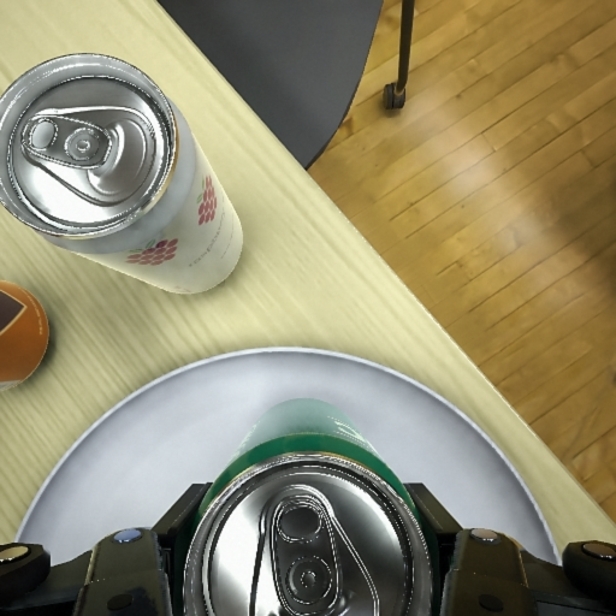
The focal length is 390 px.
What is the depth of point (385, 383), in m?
0.19
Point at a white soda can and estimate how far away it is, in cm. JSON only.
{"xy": [63, 149], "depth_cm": 10.8}
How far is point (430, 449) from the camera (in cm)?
19.6
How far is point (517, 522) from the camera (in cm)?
18.8
